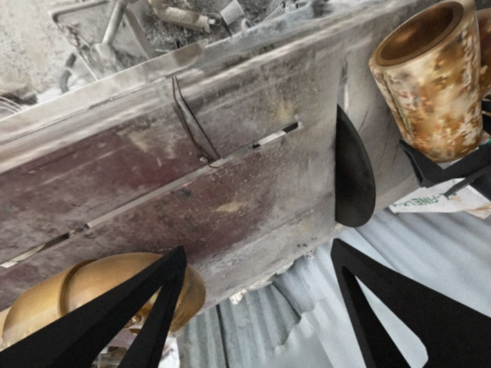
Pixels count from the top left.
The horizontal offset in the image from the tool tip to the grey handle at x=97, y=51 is 201 millimetres left.
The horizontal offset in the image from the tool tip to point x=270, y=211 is 20 millimetres right.
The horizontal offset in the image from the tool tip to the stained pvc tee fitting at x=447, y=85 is 190 millimetres right.
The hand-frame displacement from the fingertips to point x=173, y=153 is 92 millimetres left, 26 millimetres up and 118 millimetres forward.
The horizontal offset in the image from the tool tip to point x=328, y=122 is 102 millimetres right.
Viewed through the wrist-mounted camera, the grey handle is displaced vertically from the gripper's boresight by 135 millimetres up.
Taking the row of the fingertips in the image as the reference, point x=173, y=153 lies above it.
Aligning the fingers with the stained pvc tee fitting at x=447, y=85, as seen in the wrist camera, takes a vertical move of 93 millimetres up.
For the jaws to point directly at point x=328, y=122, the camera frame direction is up.
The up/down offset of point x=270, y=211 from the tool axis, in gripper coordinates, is 101 millimetres down.
